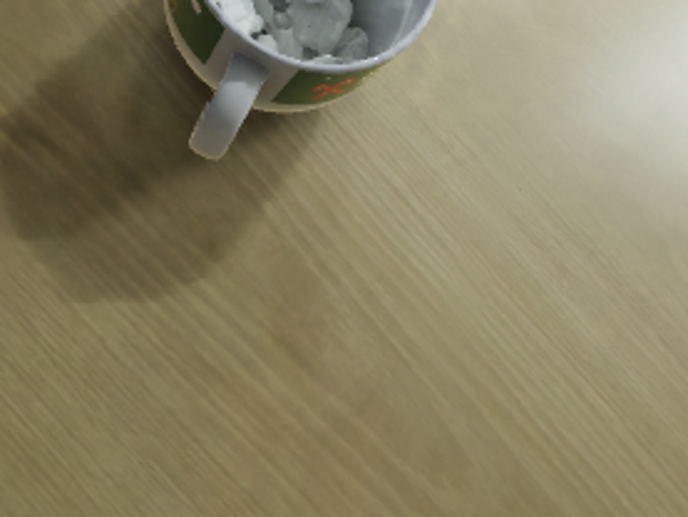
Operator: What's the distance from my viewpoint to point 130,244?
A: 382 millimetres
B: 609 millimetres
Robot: A
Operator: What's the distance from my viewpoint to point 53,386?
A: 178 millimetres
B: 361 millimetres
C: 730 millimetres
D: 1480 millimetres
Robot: B
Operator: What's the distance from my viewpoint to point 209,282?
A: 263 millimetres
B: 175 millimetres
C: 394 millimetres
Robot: C
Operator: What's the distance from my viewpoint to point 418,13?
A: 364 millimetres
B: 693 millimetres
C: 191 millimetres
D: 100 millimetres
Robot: A
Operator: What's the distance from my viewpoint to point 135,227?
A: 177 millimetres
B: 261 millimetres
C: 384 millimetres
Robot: C
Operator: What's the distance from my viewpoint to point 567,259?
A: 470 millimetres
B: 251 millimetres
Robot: A
